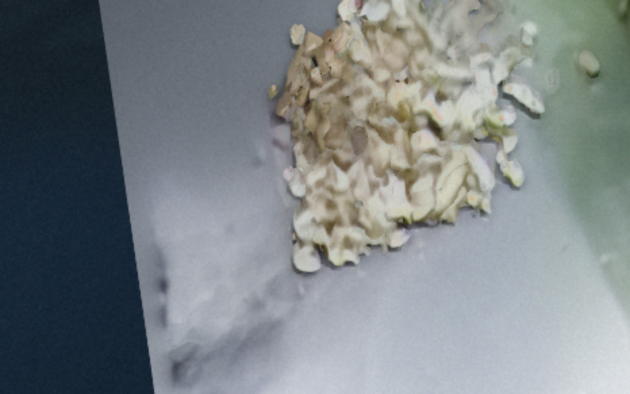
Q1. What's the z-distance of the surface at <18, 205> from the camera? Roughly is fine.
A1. around 179 cm

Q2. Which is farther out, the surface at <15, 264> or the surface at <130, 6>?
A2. the surface at <15, 264>

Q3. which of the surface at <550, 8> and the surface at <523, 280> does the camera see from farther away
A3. the surface at <550, 8>

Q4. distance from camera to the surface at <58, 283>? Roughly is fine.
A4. around 169 cm

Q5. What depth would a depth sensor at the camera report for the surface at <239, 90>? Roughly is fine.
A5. around 100 cm

